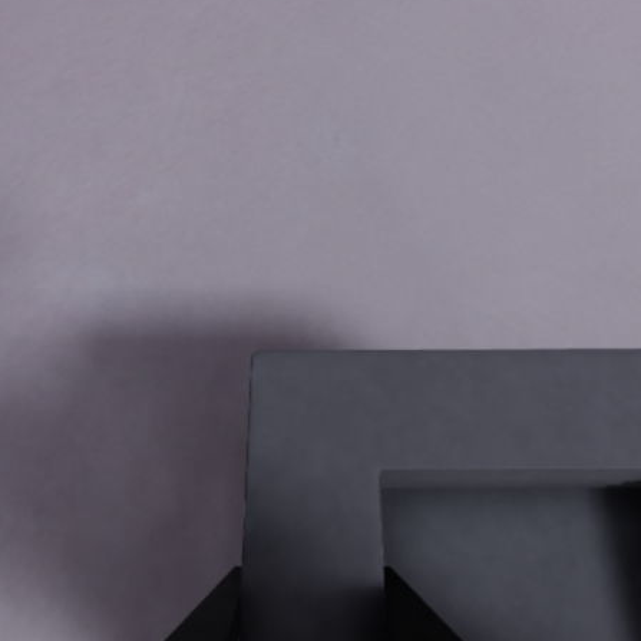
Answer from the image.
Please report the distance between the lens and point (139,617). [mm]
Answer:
Approx. 190 mm.
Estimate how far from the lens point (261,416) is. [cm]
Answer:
Approx. 9.6 cm.
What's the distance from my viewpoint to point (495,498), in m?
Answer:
Approx. 0.107 m.
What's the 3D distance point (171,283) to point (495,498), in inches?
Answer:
Approx. 6.6 in.
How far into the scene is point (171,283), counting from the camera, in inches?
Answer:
Approx. 9.4 in.
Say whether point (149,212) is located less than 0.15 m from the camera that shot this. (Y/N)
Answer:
N.
